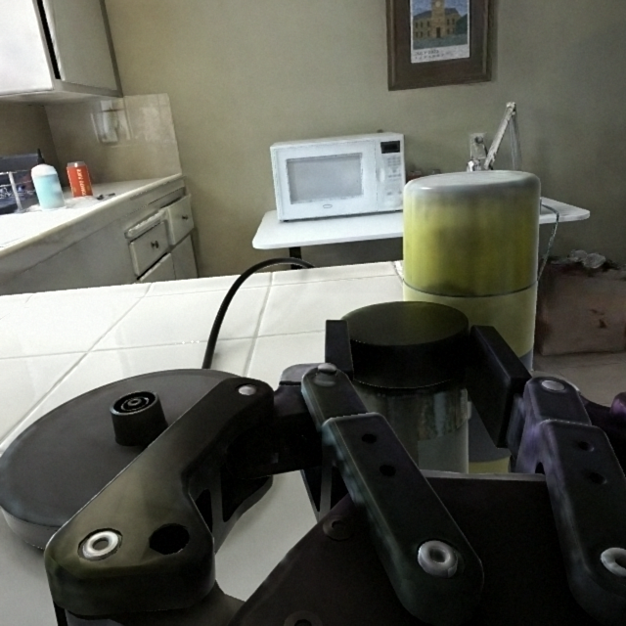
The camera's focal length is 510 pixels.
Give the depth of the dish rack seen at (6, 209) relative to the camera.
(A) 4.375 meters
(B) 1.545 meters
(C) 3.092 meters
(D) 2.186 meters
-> B
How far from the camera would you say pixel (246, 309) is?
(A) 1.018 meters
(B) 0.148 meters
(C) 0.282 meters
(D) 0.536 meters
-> D
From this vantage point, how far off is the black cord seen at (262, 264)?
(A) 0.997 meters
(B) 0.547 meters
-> B
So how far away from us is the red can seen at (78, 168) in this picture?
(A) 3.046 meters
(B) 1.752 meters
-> B
